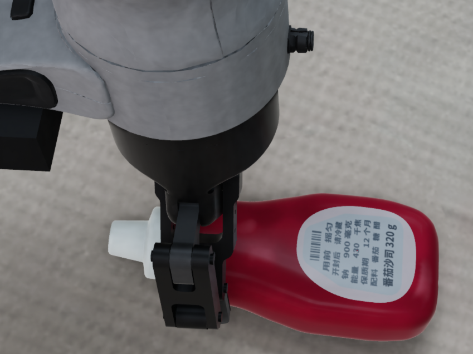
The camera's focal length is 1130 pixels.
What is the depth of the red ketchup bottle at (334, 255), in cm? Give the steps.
Physical span ≈ 7.8 cm
Opposite edges: (325, 335), (341, 194)
Span in the image = √((341 - 325)² + (335 - 194)²) = 142 px
Distance from the camera = focal length · physical span / span in the image = 1130 · 7.8 / 142 = 62.1 cm
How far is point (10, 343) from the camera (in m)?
0.595
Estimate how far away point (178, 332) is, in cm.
61.4
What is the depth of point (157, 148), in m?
0.464
